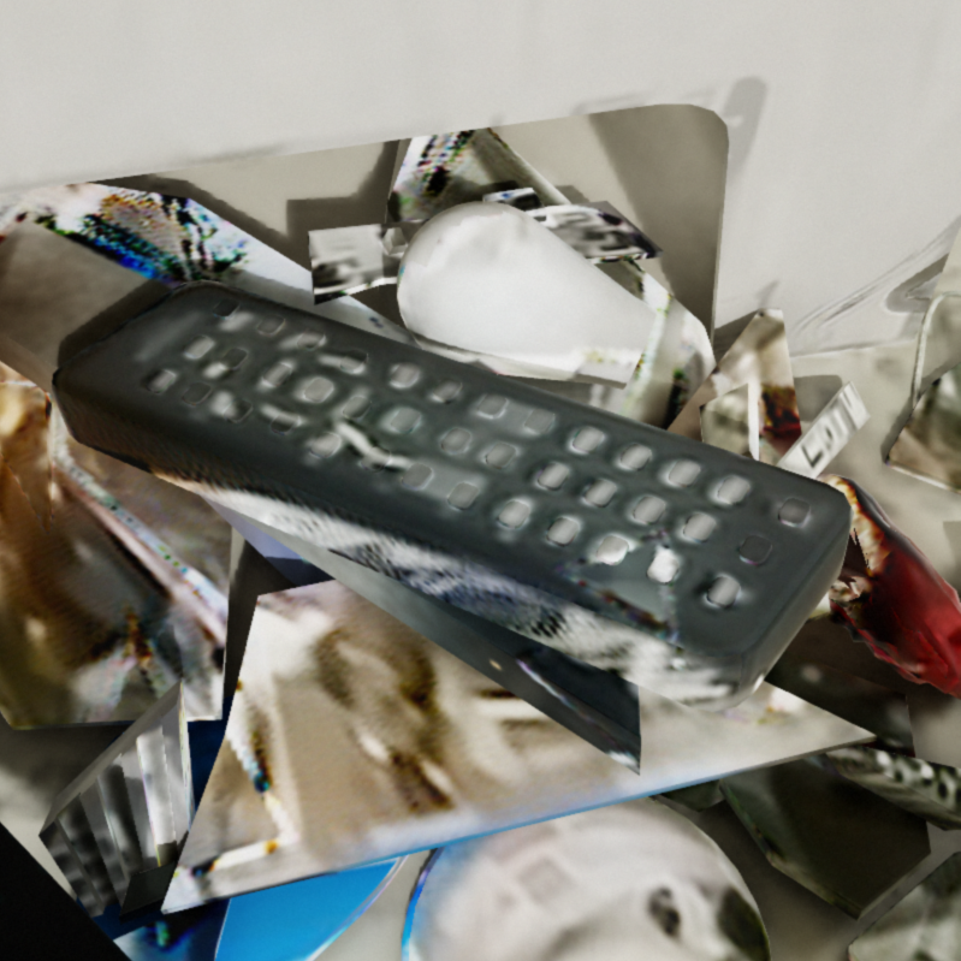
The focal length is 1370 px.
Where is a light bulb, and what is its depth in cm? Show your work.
Position in the image: (526, 289)
Edge pixels: (402, 256), (648, 338)
Size in pixels = √((648 - 402)² + (338 - 256)²) = 259 px
Real size ≈ 5.9 cm
Distance = focal length · real size / size in pixels = 1370 · 5.9 / 259 = 31.2 cm
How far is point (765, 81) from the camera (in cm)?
28.3
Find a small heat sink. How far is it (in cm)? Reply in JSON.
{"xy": [140, 822], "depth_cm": 28.2}
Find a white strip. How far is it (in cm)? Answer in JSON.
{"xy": [819, 452], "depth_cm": 31.8}
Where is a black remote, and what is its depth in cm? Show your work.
Position in the image: (181, 401)
Edge pixels: (62, 363), (811, 613)
Size in pixels = √((811 - 62)² + (613 - 363)²) = 790 px
Real size ≈ 16.9 cm
Distance = focal length · real size / size in pixels = 1370 · 16.9 / 790 = 29.3 cm
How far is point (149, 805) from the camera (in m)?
0.29
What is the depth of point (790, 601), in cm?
24.6
